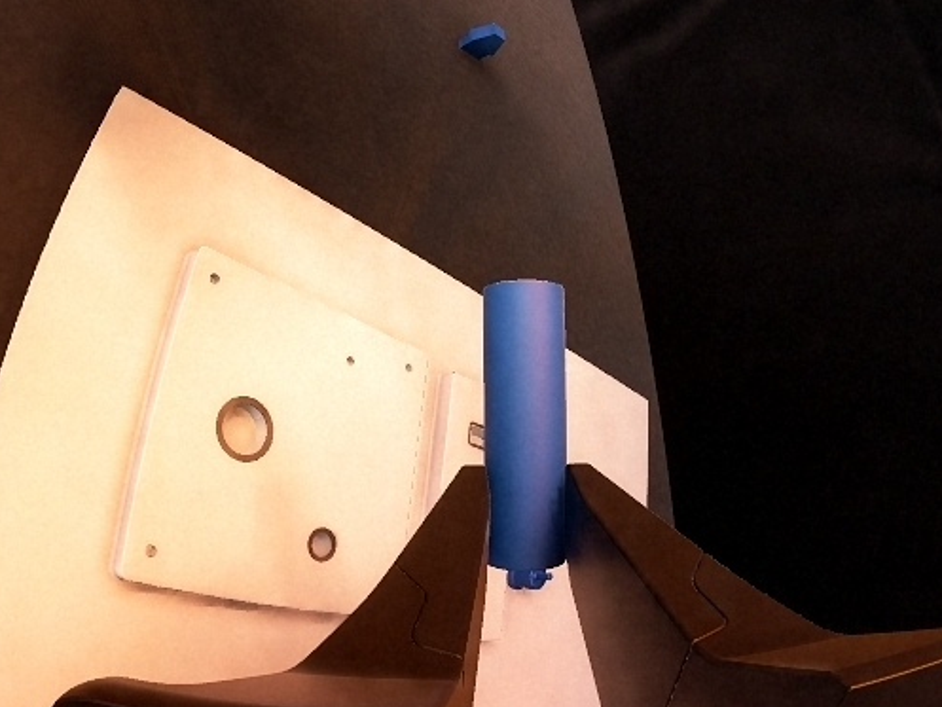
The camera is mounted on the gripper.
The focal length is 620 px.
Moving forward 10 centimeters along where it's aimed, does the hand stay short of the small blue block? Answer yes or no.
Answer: yes
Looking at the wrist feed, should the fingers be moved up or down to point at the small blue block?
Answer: up
